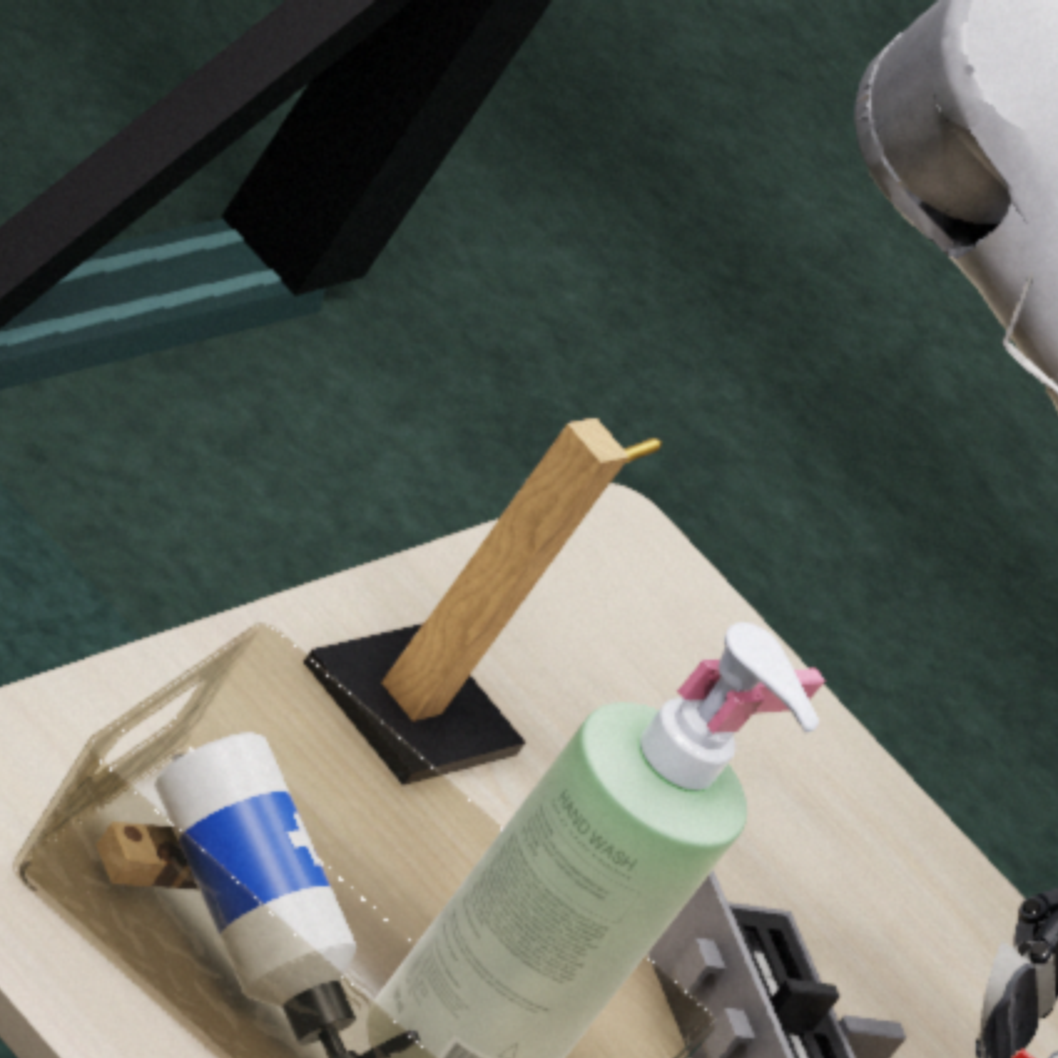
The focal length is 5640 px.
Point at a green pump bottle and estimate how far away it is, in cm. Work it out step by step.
Position in the image: (561, 949)
Opposite edges: (492, 844), (642, 960)
Apparent size = √((642 - 492)² + (960 - 844)²) = 190 px
Physical size ≈ 7.7 cm
Depth = focal length × physical size / apparent size = 5640 × 7.7 / 190 = 228.6 cm
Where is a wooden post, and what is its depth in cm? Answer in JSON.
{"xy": [419, 710], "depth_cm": 251.5}
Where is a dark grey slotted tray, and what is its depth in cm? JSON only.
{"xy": [792, 1006], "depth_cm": 247.0}
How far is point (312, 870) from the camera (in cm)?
231.7
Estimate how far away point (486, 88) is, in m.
3.86
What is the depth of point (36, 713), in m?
2.39
